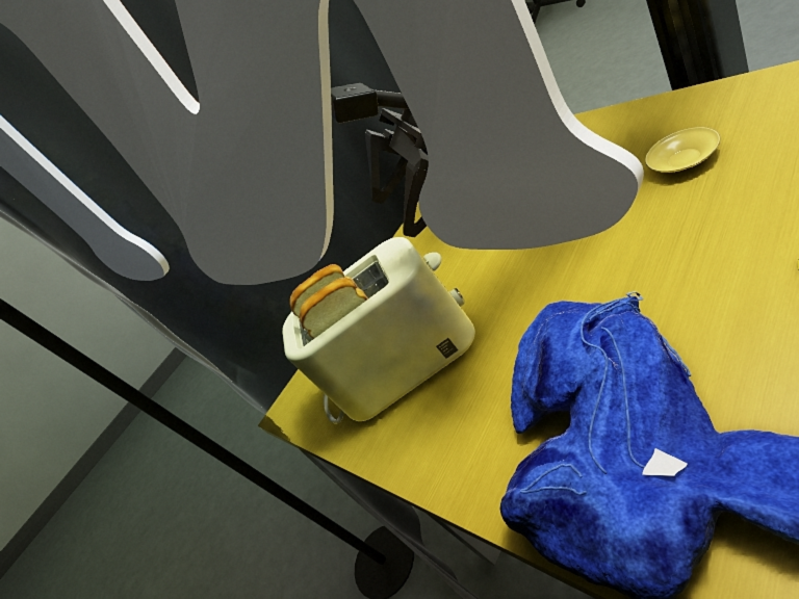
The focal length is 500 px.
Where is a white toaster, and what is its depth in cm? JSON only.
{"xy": [361, 360], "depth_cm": 66.7}
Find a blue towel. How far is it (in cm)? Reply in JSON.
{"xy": [664, 491], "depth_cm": 40.6}
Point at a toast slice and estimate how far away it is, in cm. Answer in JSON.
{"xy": [328, 297], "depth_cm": 62.4}
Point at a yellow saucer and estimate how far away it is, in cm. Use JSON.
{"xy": [681, 154], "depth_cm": 73.7}
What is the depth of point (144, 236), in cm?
114.3
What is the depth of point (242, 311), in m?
1.287
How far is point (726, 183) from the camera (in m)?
0.659
